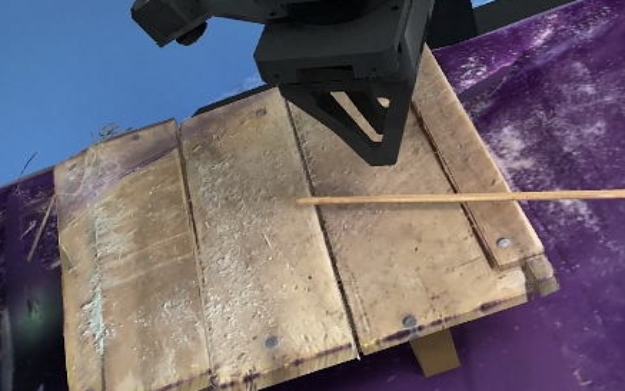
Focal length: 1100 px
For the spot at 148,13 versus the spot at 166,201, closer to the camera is the spot at 148,13.
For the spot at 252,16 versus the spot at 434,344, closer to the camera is the spot at 252,16.
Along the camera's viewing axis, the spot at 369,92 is 57.3 cm out.
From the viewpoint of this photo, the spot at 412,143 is 63.8 cm away.
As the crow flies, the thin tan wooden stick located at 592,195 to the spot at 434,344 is 11.4 cm.
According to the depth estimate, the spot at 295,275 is 57.9 cm from the camera.
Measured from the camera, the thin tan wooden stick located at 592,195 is 56.2 cm away.
